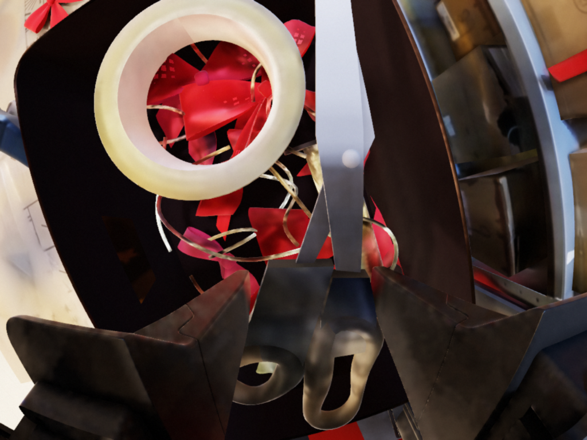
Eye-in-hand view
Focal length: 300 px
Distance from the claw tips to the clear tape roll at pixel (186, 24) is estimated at 13.7 centimetres.
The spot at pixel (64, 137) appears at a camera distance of 13.6 centimetres.
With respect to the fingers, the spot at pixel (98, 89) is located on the left.
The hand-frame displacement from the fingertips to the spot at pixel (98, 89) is 9.9 centimetres left, 8.1 centimetres up and 3.7 centimetres forward.
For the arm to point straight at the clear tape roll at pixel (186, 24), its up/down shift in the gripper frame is 11.2 centimetres up.
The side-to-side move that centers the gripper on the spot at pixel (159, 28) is 6.8 centimetres left.
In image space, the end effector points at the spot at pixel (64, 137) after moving up.
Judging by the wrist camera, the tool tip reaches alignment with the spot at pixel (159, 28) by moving up.
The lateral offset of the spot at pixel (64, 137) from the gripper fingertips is 13.9 centimetres left.
